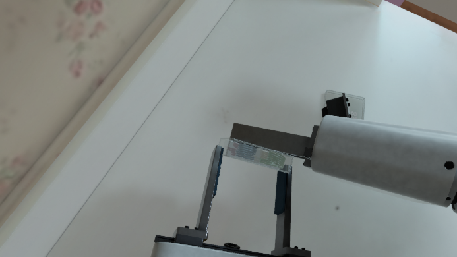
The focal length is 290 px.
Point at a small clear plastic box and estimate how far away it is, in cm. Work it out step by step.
Position in the image: (274, 159)
Edge pixels: (252, 164), (257, 145)
Apparent size = sqrt((257 - 252)^2 + (164 - 145)^2) = 20 px
Real size ≈ 1.9 cm
Depth = focal length * real size / apparent size = 290 * 1.9 / 20 = 27.6 cm
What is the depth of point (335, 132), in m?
0.201
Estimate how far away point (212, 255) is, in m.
0.238
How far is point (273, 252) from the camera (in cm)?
29.5
